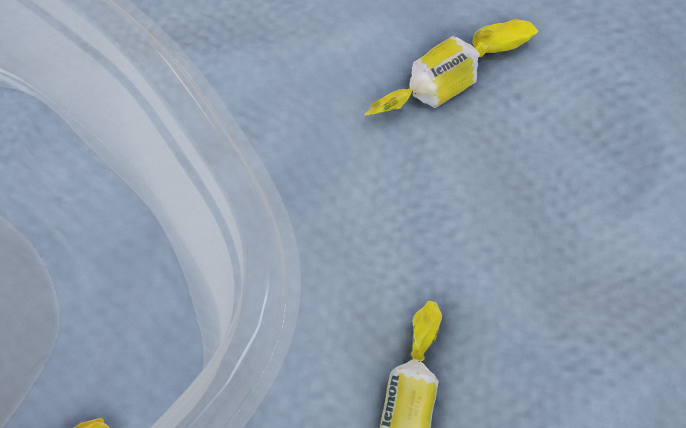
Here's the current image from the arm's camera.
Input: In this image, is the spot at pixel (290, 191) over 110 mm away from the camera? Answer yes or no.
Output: Yes
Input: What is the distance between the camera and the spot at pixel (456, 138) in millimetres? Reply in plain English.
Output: About 273 mm from the camera.
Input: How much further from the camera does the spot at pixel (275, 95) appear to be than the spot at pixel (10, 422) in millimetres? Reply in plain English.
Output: It's 37 mm farther away.
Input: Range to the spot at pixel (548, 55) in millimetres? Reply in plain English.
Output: Close to 282 mm.
